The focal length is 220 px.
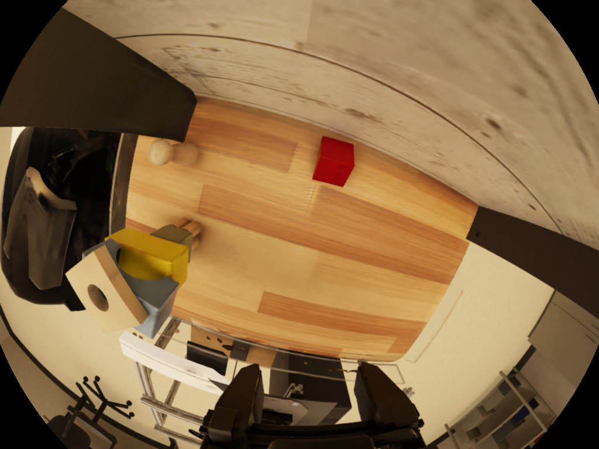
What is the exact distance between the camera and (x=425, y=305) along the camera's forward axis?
0.239 m

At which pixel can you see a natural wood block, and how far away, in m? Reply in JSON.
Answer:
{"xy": [128, 313], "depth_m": 0.081}

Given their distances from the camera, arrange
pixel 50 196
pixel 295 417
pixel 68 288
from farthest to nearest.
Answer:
pixel 295 417, pixel 68 288, pixel 50 196

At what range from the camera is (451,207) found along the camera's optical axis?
206 mm

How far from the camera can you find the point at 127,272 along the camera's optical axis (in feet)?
0.391

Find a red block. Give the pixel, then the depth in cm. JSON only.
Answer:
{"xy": [331, 171], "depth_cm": 18.1}

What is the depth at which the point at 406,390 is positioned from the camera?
1.074 ft

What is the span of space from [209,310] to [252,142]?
186mm

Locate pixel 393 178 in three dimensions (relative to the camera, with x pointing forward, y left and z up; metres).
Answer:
(0.196, -0.089, 0.044)

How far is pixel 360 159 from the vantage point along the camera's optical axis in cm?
19.0

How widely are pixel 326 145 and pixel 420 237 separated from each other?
0.139 metres

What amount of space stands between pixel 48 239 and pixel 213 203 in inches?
8.12

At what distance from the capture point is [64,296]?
6.26 inches

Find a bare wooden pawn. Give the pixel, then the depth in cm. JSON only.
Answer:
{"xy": [161, 148], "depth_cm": 12.6}

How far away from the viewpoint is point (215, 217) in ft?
0.652

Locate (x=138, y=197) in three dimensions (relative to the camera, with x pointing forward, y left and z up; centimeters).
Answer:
(18.9, 16.8, 2.8)

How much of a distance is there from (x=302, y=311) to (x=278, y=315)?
0.027 metres

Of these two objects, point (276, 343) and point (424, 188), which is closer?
point (424, 188)

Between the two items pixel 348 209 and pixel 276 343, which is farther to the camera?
pixel 276 343

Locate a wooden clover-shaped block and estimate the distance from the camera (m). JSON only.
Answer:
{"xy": [192, 228], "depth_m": 0.180}

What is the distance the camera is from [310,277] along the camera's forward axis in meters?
0.219
